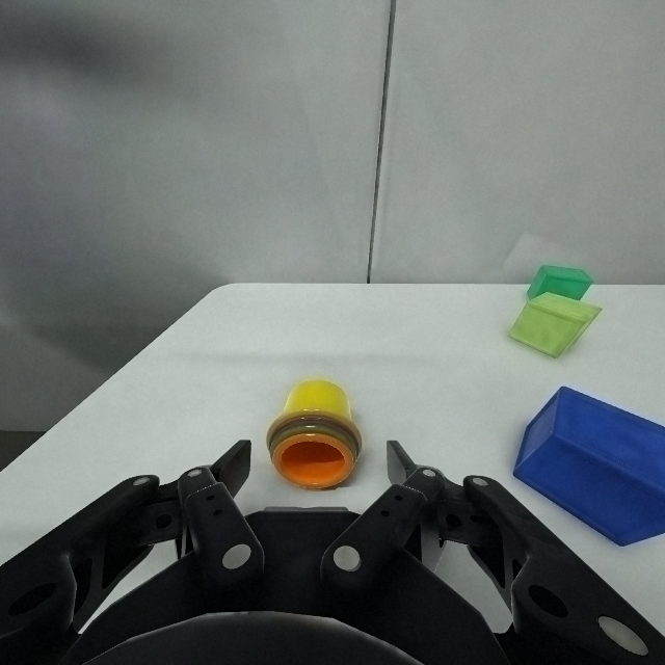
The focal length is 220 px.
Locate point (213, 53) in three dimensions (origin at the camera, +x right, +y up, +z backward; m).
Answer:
(-0.157, 0.367, -0.285)

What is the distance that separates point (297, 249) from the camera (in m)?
0.424

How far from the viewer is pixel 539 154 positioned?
0.333m

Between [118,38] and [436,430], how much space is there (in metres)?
0.599

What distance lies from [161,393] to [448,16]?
54.8 centimetres

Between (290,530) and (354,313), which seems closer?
(290,530)

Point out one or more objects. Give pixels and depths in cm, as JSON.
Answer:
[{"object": "small yellow stacking cup", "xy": [315, 403], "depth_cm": 14.3}, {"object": "light green cube", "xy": [556, 318], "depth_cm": 24.7}, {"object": "blue cube", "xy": [604, 480], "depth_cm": 11.9}, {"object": "orange stacking cup", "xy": [317, 455], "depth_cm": 16.1}]

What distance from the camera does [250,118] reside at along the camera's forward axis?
0.319m

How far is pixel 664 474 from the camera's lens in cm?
10.9

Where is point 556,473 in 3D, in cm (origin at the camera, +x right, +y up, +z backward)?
(14.0, -8.8, -13.5)

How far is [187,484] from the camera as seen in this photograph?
3.31 inches

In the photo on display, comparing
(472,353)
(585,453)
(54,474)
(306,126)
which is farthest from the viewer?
(306,126)

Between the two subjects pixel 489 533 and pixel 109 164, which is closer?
pixel 489 533

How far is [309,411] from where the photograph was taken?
0.428 feet

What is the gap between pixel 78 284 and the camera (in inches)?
18.87

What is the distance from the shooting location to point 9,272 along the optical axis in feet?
1.537

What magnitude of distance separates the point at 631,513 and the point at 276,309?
0.383 metres

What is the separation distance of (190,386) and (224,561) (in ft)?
0.725
